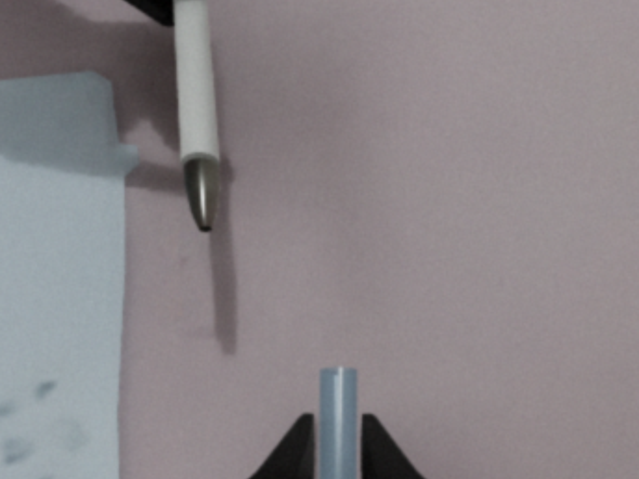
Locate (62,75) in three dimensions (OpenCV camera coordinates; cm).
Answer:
(-11.1, -6.8, 21.7)

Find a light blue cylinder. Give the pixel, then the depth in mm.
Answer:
(331, 396), 102 mm

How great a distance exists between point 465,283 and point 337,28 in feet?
0.470

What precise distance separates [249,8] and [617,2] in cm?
19.6

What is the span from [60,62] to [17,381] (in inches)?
5.69

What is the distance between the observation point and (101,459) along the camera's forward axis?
14.1cm

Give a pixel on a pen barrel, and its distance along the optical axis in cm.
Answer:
(190, 88), 11.4 cm

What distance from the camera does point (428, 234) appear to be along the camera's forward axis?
0.183 m

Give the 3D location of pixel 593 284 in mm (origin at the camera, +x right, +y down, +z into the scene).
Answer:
(114, 20, 172)

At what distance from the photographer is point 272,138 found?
20.5 cm

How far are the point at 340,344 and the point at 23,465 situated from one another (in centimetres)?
11.1

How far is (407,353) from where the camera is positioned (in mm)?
160

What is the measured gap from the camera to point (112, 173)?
0.194m

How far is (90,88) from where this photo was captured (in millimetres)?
214

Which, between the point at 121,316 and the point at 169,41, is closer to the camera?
the point at 121,316

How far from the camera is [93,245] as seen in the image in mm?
177

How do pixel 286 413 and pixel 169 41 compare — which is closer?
pixel 286 413

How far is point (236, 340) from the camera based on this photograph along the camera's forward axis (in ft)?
0.534
